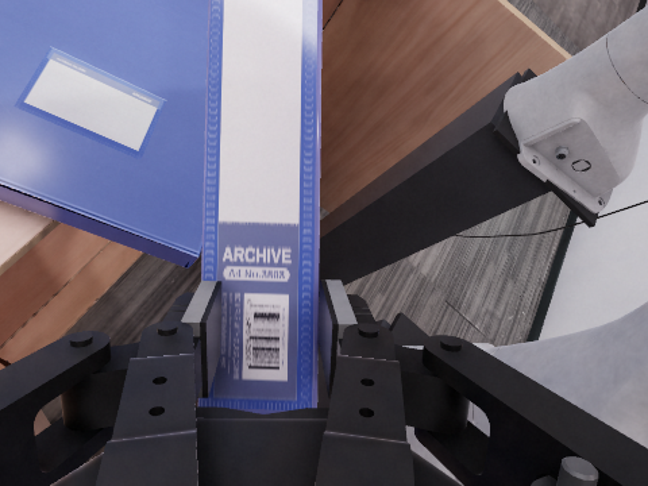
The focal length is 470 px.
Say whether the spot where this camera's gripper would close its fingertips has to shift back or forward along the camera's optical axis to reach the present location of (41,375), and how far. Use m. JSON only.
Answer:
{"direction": "back", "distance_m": 0.063}

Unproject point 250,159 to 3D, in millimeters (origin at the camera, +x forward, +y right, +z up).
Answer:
(149, -24, 27)

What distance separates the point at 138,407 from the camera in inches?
2.87

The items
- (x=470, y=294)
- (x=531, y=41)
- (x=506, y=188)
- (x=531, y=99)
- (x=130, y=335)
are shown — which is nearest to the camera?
(x=531, y=99)

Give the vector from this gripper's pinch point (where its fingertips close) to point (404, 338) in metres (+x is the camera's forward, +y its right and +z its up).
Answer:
(0.324, 0.097, -0.072)

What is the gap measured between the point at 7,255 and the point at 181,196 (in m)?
0.136

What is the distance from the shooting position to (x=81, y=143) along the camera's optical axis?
1.141ft

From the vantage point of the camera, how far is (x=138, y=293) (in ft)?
3.968

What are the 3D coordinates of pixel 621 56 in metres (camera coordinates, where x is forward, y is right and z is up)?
(0.573, 0.346, 0.218)

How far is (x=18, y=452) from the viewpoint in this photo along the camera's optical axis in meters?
0.082

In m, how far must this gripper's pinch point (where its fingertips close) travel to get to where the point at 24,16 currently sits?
0.366

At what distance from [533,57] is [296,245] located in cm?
91.0

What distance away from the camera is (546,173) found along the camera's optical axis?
679mm

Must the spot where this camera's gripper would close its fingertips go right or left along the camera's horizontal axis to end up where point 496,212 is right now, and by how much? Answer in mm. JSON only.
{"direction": "right", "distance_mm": 298}

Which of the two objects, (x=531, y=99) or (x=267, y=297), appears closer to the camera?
(x=267, y=297)

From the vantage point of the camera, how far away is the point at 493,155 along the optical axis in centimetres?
71.5

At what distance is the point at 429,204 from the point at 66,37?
63.1cm

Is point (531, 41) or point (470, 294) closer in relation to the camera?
point (531, 41)

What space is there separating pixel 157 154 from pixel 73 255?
450mm

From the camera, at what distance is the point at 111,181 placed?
1.148 feet

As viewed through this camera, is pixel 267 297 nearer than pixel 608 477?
No

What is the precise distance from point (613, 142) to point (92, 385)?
0.703 metres

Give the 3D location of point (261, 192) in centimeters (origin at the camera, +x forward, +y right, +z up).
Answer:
(14.9, -2.0, 1.6)

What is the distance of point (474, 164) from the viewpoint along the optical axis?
0.741m

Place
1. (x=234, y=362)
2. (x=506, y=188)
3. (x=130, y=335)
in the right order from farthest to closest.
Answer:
(x=130, y=335), (x=506, y=188), (x=234, y=362)

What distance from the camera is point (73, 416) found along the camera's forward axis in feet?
0.329

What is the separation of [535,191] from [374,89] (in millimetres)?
483
